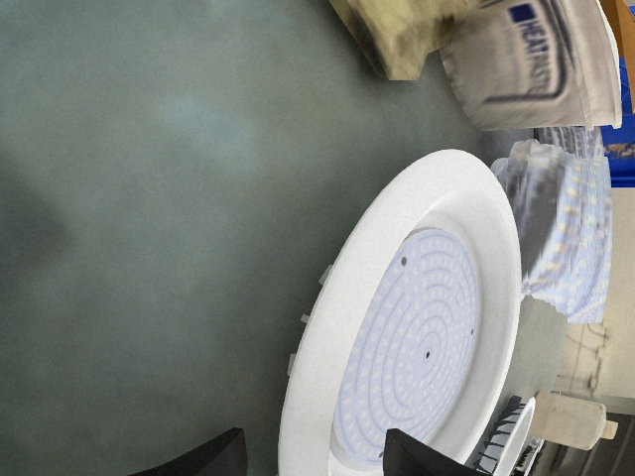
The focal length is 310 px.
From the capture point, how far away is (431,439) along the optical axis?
13.9 centimetres

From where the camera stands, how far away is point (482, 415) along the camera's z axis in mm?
143

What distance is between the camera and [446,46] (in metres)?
0.145

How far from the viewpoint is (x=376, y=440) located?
108 mm

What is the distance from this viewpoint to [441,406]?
0.462ft

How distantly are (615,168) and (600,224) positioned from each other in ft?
1.919

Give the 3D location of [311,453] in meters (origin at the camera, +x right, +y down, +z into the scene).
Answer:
(-0.002, 0.050, 0.061)

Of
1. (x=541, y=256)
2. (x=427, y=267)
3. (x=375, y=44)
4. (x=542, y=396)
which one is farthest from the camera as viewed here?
(x=542, y=396)

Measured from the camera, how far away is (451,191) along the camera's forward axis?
0.095 m

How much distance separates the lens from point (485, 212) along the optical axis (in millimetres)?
125

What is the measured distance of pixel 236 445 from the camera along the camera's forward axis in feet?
0.207

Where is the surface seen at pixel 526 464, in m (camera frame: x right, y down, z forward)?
(0.494, 0.536, 0.487)

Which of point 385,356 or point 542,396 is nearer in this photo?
point 385,356

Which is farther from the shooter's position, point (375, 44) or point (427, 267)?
point (427, 267)

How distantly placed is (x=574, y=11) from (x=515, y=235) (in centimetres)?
12.1

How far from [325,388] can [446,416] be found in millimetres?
132

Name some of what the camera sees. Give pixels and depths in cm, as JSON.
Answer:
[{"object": "plastic bottle", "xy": [558, 410], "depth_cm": 38.1}, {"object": "led discs", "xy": [573, 257], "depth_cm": 12.5}, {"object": "white round led housing", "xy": [457, 193], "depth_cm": 10.1}]

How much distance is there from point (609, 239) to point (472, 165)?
0.315ft
